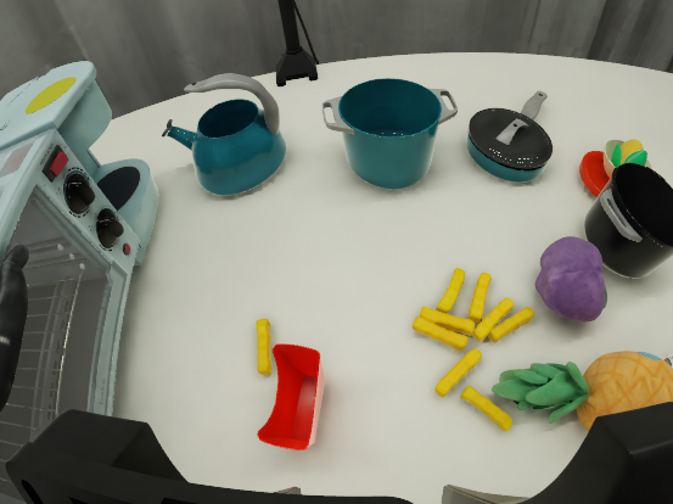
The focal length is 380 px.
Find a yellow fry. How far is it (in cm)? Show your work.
Location: (443, 386)
Opposite edges: (436, 393), (479, 351)
Size in pixels = sqrt((479 - 436)^2 + (393 - 351)^2) = 60 px
Real size: about 5.3 cm
Depth = focal length * real size / size in pixels = 380 * 5.3 / 60 = 33.6 cm
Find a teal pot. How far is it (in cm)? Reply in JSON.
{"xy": [383, 112], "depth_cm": 44.4}
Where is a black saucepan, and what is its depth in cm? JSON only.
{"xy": [638, 240], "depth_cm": 30.2}
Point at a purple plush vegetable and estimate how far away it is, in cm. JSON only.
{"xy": [570, 292], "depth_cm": 30.3}
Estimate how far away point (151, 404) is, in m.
0.311
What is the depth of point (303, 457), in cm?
29.4
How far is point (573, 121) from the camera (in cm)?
49.8
